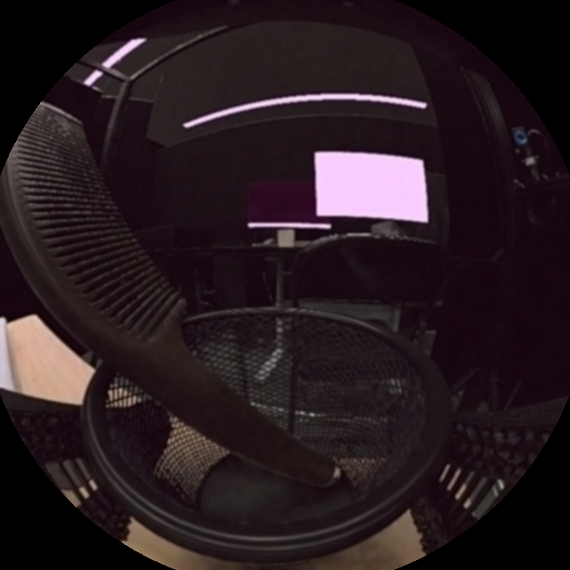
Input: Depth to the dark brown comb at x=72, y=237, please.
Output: 31 millimeters
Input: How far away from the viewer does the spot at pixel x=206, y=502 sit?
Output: 61 millimeters
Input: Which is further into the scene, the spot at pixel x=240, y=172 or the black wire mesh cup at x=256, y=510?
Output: the spot at pixel x=240, y=172
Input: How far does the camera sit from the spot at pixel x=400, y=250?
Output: 432 millimeters
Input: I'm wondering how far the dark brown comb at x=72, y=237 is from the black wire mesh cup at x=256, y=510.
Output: 133 millimeters
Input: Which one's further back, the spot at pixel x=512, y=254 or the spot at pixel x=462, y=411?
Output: the spot at pixel x=462, y=411
